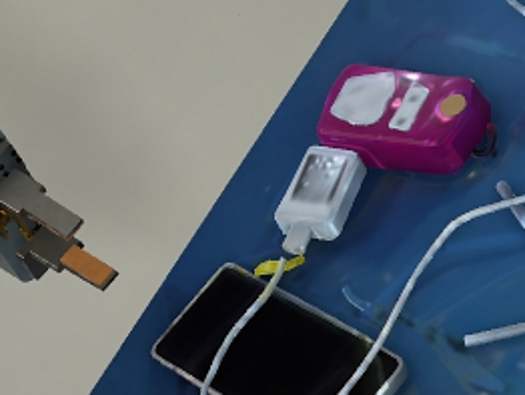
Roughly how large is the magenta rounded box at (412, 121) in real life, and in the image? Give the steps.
Actual size ~ 11.4 cm
Opposite edges: (322, 110), (496, 132)
Apparent size = sqrt((496 - 322)**2 + (132 - 110)**2) = 175 px
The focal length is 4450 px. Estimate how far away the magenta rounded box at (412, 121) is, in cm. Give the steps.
Depth = focal length * actual size / apparent size = 4450 * 11.4 / 175 = 289.9 cm
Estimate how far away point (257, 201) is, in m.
2.796
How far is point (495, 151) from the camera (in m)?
2.744
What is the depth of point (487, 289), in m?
2.679
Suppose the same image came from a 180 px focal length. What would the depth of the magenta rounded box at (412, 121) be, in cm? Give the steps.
Depth = focal length * actual size / apparent size = 180 * 11.4 / 175 = 11.7 cm
